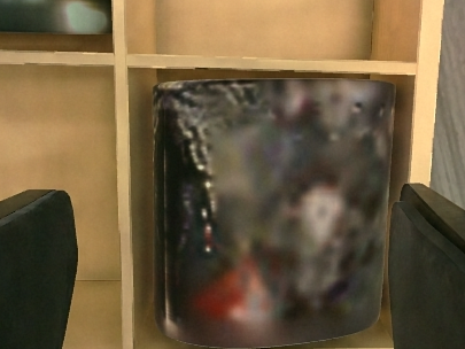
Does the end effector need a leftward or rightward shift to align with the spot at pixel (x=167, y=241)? left
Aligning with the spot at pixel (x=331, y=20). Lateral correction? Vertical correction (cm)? right: 2.2, up: 4.8
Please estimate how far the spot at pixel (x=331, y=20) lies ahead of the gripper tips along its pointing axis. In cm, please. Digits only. 10.9
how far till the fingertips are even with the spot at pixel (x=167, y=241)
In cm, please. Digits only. 5.6
